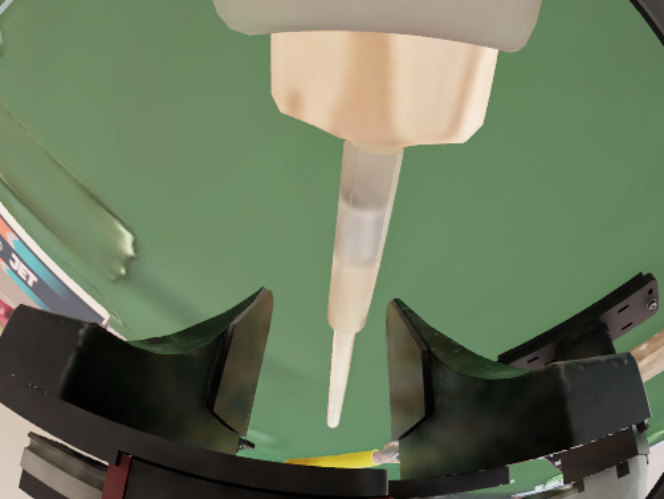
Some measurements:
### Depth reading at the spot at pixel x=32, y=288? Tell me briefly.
31.3cm, roughly.

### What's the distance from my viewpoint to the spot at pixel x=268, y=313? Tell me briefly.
The depth is 14.1cm.

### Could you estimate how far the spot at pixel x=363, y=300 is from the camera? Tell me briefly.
Close to 22.4cm.

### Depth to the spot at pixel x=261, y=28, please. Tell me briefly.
I'd estimate 9.8cm.

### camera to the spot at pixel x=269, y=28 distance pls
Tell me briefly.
It's roughly 9.9cm from the lens.

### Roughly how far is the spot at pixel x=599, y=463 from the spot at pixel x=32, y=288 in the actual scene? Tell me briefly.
That's roughly 66.6cm.

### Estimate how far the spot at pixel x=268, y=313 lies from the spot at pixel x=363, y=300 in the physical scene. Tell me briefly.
9.8cm

